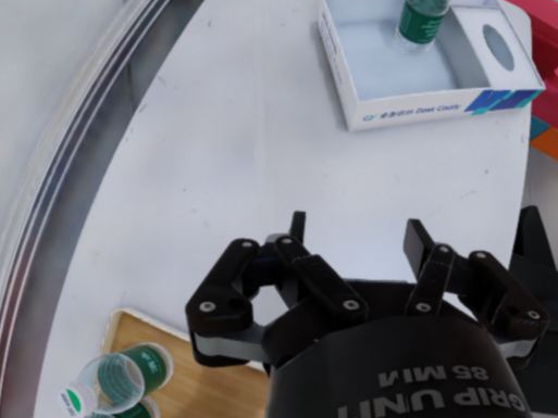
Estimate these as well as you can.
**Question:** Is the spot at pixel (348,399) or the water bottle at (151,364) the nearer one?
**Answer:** The spot at pixel (348,399).

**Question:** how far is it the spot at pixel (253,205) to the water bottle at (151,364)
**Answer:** Roughly 235 millimetres.

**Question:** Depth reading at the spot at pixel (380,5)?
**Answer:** Roughly 462 millimetres.

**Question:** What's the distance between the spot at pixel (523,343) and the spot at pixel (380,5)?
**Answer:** Roughly 519 millimetres.

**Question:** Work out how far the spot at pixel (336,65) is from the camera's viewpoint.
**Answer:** Roughly 444 millimetres.

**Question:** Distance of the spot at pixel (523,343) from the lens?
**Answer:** Roughly 104 millimetres.

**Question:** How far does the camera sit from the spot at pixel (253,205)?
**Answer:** Roughly 449 millimetres.

